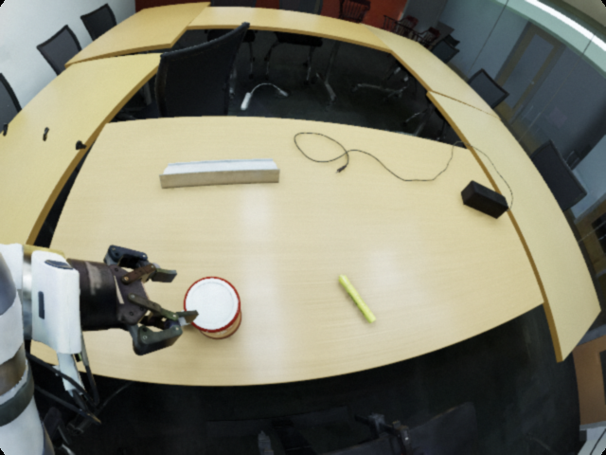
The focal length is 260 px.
<question>Who is nearer to the camera, the black speaker at [473, 191] or the yellow marker at [354, 293]?</question>
<answer>The yellow marker.</answer>
<question>Where along the depth axis is the long metal bar at [239, 174], counting from the camera?</question>
<answer>Roughly 609 millimeters.</answer>
<question>If I'm looking through this camera, how far away is the surface at [564, 348]?</question>
<answer>Roughly 534 millimeters.</answer>
<question>What's the spatial distance between the yellow marker at [354, 293] and the black speaker at [473, 191]?</question>
<answer>Roughly 566 millimeters.</answer>
